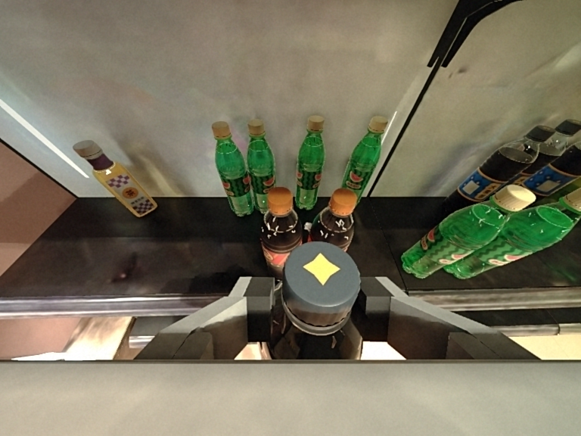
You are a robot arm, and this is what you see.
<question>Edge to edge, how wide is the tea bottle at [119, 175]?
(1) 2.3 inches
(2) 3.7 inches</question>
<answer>(1) 2.3 inches</answer>
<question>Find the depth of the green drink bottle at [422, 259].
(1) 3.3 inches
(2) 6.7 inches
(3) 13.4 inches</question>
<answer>(3) 13.4 inches</answer>
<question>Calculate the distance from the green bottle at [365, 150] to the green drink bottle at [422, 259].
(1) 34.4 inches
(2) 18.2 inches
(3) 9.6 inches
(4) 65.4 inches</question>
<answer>(3) 9.6 inches</answer>
